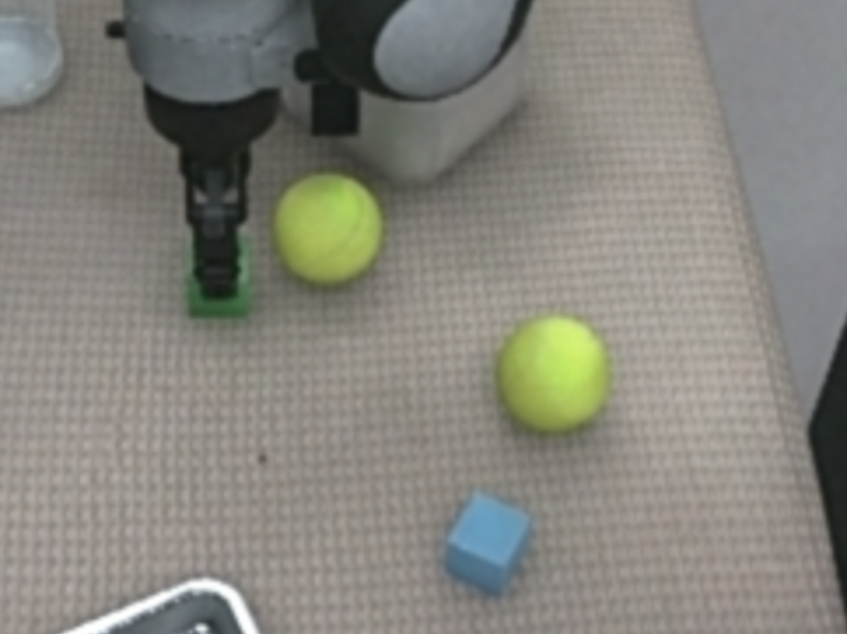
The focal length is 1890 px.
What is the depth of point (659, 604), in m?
1.051
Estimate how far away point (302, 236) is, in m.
1.138
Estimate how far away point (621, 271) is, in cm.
121.3
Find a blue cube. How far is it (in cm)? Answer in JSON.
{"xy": [498, 555], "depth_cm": 102.2}
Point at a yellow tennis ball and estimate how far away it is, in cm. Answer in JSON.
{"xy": [316, 239], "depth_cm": 113.6}
